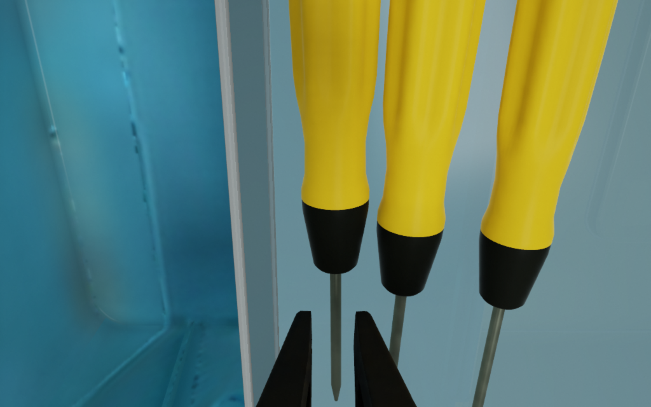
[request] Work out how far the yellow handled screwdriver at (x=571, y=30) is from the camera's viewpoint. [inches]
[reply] 3.3 inches or so.
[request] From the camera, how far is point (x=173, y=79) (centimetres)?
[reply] I'd estimate 17.3 centimetres.
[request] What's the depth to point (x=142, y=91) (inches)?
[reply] About 6.9 inches.
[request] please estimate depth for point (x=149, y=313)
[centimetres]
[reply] The depth is 21.7 centimetres.
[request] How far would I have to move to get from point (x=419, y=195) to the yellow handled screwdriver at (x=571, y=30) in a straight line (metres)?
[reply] 0.042 metres
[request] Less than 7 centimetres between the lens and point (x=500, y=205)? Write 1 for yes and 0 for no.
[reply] 0
